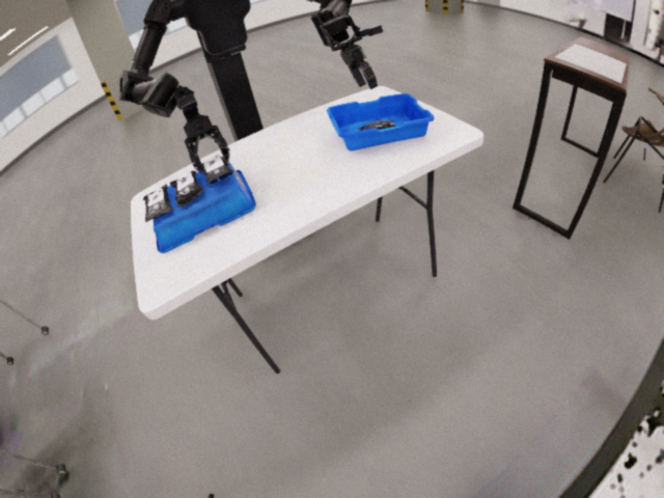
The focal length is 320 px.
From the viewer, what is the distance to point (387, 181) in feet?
2.850

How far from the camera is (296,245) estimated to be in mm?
1806

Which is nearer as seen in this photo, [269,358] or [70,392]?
[269,358]

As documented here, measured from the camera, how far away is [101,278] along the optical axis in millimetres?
1916

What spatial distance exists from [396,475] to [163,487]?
1003 mm

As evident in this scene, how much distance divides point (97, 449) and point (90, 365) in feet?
1.746

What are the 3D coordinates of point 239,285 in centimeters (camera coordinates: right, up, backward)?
(-50.3, -19.9, -167.9)

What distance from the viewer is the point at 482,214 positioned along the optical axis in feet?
5.692

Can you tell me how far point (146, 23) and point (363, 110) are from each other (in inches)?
35.35

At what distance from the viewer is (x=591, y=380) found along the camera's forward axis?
1.002m

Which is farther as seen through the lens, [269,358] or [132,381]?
[132,381]

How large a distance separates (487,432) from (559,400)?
35.7 centimetres

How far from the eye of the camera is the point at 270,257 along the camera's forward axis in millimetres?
1776

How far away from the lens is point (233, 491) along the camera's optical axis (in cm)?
98.7

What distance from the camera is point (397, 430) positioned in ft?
3.563

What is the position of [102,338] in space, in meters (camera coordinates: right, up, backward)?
(-1.414, -0.552, -1.567)
